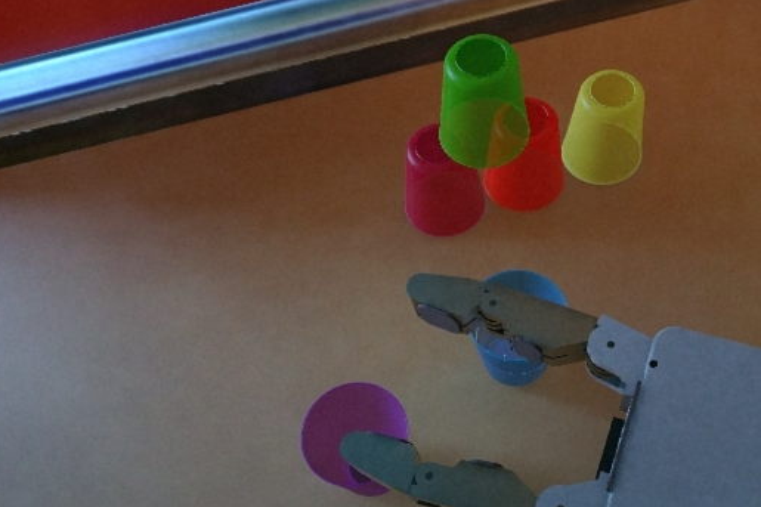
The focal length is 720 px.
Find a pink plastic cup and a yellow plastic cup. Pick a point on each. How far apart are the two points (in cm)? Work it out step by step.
Pink plastic cup: at (429, 200), depth ≈ 64.2 cm
Yellow plastic cup: at (608, 102), depth ≈ 62.9 cm
Gap across the image ≈ 17.7 cm
Depth gap = 64.2 − 62.9 = 1.3 cm
Total distance = √(gap across the image² + depth gap²) = √(17.7² + 1.3²) = 17.7 cm
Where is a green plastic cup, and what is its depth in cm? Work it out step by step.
Pixel: (489, 139)
Edge pixels: (484, 34), (484, 168)
Apparent size = 168 − 34 = 134 px
Real size ≈ 10.3 cm
Depth = focal length × real size / apparent size = 720 × 10.3 / 134 = 55.3 cm
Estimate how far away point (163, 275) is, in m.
0.69
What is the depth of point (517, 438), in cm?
59.5
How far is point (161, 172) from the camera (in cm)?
73.7
